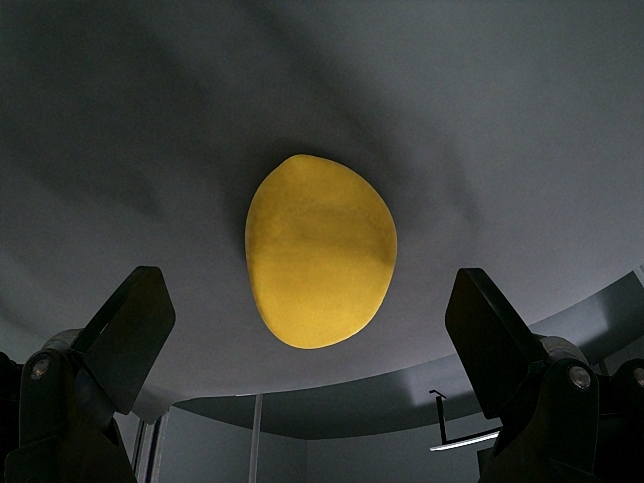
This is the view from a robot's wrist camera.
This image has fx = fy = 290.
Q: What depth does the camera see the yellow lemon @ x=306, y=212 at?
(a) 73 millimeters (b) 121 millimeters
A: a
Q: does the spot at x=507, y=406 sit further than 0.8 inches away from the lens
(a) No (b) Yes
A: b
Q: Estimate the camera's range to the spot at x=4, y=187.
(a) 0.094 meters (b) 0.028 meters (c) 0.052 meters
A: a
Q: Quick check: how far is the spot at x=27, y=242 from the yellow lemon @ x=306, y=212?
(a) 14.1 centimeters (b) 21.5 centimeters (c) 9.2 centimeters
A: b
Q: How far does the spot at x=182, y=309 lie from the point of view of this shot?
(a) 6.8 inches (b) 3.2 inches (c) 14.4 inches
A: a
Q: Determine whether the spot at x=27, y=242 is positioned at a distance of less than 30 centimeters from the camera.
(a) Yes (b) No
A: a
